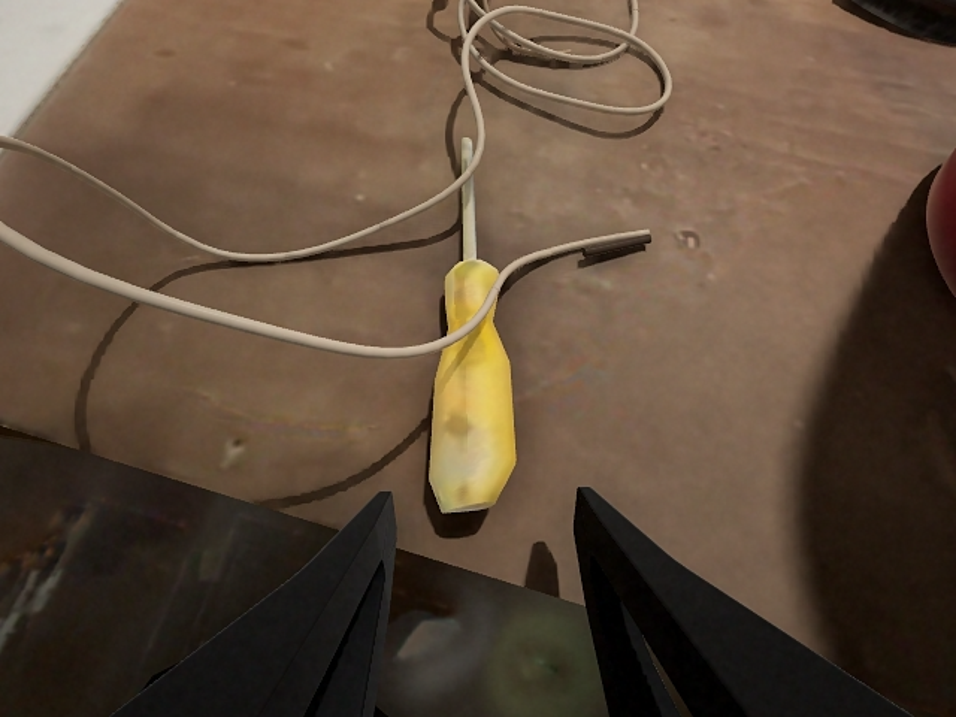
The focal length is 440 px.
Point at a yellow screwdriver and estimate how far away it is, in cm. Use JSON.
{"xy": [474, 474], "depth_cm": 11.0}
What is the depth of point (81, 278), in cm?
7.0
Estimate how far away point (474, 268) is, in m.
0.136
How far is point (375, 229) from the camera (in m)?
0.149
